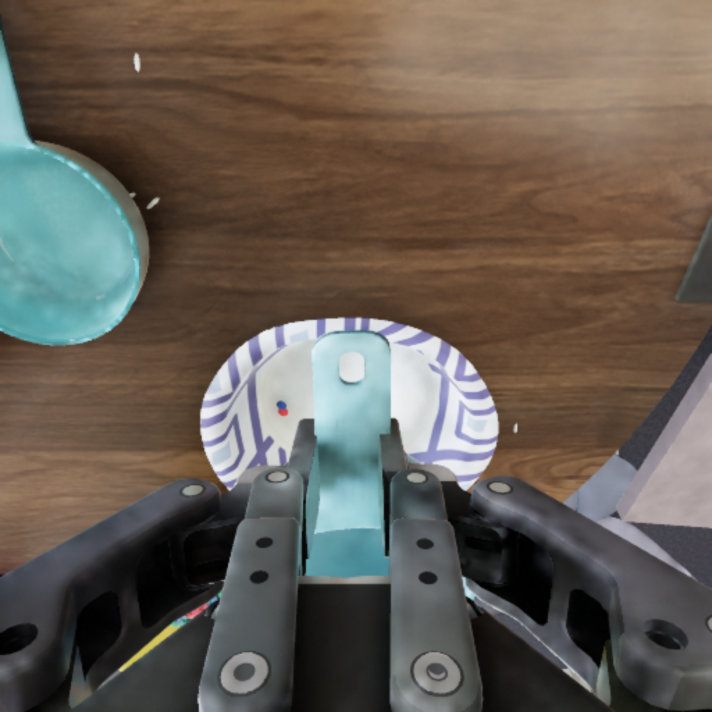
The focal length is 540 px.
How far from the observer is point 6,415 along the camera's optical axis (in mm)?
310

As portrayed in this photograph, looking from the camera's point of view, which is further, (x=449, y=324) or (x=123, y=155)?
(x=449, y=324)

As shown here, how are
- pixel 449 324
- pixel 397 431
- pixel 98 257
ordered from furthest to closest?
pixel 449 324
pixel 98 257
pixel 397 431

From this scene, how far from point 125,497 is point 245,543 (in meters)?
0.293

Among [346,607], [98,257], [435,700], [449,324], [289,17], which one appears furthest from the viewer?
[449,324]

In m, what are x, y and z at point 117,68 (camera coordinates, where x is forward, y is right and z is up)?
(0.210, -0.093, 0.111)

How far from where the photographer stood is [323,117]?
221 mm

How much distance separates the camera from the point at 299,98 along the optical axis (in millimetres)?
217

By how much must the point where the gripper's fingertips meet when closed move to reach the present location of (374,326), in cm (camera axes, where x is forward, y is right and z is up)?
(6.4, 1.0, 4.2)

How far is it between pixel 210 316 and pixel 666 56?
226mm

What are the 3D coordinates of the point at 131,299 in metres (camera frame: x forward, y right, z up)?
(0.222, -0.092, 0.023)

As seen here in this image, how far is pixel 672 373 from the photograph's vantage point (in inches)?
11.80

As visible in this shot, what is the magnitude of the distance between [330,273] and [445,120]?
8.5 cm

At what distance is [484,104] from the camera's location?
8.62 inches

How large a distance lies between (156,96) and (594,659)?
23.3 centimetres

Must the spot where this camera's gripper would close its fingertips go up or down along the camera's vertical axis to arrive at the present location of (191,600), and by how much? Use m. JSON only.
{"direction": "down", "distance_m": 0.025}

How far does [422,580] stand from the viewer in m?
0.087

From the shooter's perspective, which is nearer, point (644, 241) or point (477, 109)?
point (477, 109)

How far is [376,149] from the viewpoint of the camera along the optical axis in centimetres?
22.8

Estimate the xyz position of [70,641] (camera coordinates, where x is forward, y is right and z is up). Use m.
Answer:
(0.087, -0.046, -0.046)

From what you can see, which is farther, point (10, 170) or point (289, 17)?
point (10, 170)

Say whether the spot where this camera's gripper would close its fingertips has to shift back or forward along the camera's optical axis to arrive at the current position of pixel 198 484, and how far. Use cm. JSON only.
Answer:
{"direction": "back", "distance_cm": 4.9}

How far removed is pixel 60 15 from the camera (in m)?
0.199

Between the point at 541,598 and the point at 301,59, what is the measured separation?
20.0 cm

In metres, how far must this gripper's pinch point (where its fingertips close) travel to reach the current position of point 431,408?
0.140

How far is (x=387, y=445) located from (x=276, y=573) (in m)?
0.065

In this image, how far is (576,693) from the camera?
7.5 centimetres
